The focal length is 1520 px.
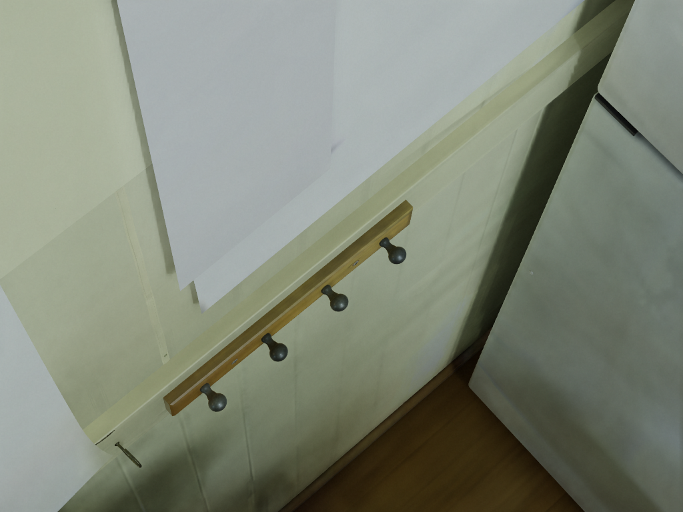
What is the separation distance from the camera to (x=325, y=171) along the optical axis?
1.293 metres

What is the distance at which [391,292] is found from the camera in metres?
1.924

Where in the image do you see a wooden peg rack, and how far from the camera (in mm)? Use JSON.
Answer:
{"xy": [241, 346], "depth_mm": 1488}

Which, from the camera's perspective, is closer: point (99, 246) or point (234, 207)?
point (99, 246)

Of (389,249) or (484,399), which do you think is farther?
(484,399)

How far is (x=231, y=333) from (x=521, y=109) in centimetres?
40.1

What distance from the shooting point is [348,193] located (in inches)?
55.98

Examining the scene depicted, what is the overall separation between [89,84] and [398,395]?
171.0 centimetres

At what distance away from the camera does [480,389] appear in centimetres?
259.8

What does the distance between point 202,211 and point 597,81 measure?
825 mm

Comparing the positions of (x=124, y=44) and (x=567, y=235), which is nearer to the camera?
(x=124, y=44)

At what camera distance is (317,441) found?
2.344m

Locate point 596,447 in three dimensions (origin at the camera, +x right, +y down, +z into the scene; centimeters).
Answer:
(39.0, 29.2, 231.8)

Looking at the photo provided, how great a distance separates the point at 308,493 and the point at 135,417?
3.907ft

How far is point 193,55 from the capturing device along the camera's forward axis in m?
0.953

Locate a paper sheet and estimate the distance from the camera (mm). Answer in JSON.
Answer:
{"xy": [218, 91], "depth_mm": 1019}

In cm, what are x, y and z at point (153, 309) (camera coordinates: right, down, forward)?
(-16.2, 4.6, 130.6)

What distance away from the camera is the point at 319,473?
8.524 feet

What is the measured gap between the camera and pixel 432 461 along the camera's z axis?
2646 mm
